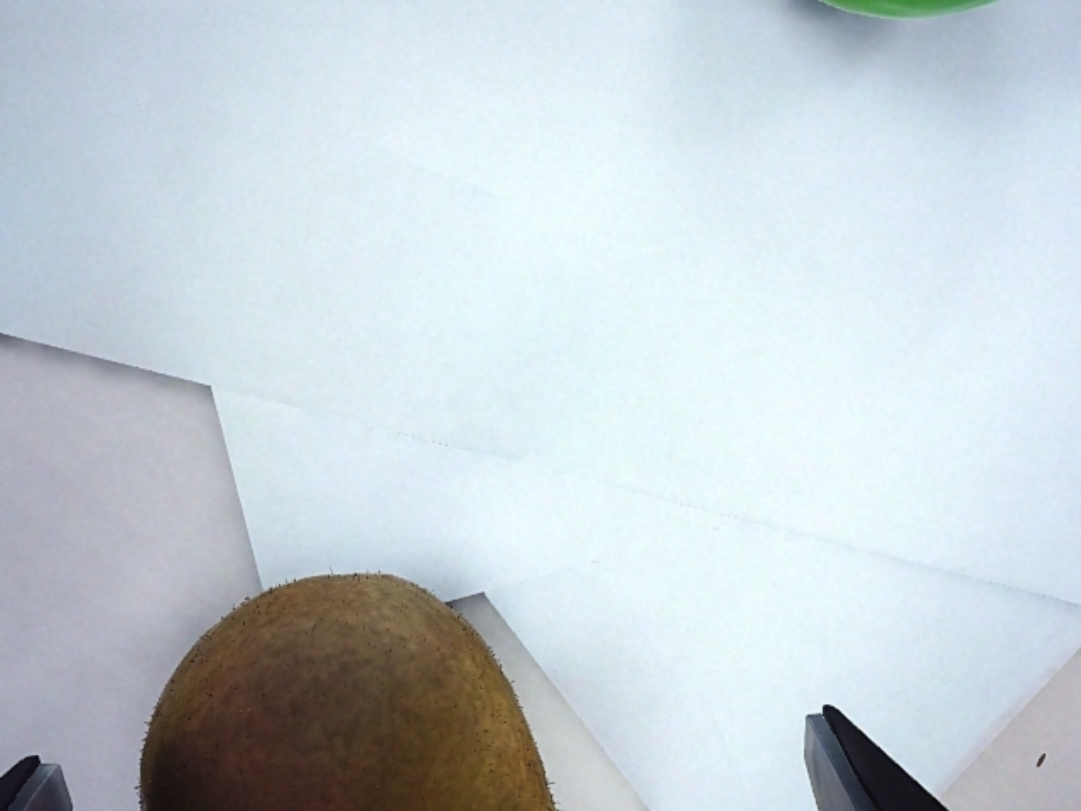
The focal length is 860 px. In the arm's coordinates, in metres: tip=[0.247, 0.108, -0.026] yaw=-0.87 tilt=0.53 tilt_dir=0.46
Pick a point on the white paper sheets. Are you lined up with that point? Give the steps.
White paper sheets: pixel (315, 315)
Going straight down, the gripper lands at: (419, 771)
Gap right in the image ≈ -0.015 m
Gap up in the image ≈ 0.068 m
Image right, in the arm's axes = (cos(yaw), sin(yaw)) = (cos(-0.87), sin(-0.87)) = (0.645, -0.764)
Image up, in the arm's axes = (-sin(yaw), cos(yaw)) = (0.764, 0.645)
Move = gap right * image right + gap up * image up = -0.015 * (0.645, -0.764) + 0.068 * (0.764, 0.645) = (0.042, 0.055) m
Goal = tip + move = (0.247, 0.108) + (0.042, 0.055) = (0.289, 0.163) m
Distance to move = sqrt(0.042^2 + 0.055^2) = 0.069 m
Lined up (within 0.02 m)? 0.069 >= 0.02, so no
